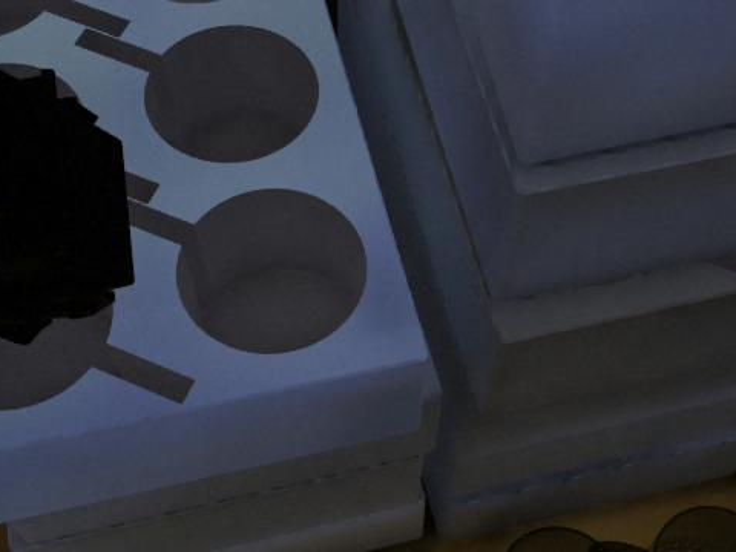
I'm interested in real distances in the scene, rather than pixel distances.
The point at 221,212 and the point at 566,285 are 10.8 cm apart.
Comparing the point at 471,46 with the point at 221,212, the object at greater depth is the point at 221,212.
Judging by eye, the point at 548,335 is 31.7 cm from the camera.
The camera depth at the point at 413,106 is 36.9 cm.
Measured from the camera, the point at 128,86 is 35.9 cm away.
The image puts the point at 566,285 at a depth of 32.0 cm.
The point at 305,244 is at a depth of 36.9 cm.
